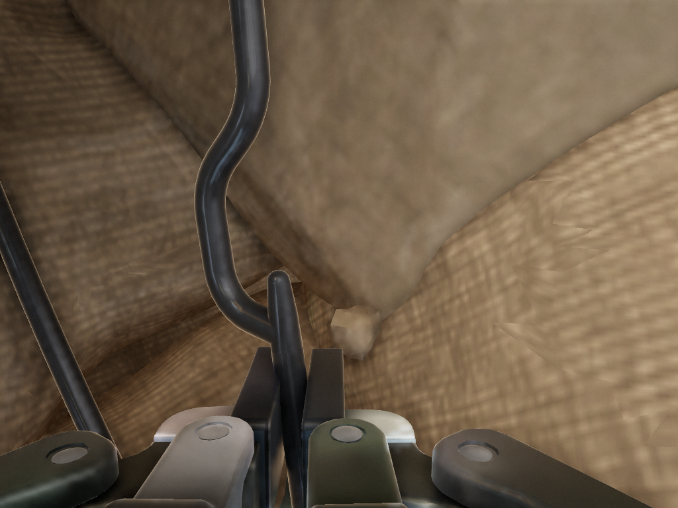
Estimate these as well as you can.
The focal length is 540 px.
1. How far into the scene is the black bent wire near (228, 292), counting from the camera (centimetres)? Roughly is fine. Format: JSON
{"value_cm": 11}
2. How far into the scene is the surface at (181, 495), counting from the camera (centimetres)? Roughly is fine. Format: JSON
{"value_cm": 7}
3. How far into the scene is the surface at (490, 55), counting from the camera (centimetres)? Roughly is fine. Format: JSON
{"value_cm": 12}
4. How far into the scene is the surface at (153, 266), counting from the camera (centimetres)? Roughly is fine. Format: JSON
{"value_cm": 19}
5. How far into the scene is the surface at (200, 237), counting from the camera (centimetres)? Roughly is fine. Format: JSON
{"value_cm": 11}
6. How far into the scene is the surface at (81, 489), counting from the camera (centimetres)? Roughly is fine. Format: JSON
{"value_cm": 7}
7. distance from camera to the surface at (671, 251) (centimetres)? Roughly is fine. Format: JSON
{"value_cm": 10}
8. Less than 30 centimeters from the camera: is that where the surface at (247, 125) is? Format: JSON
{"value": true}
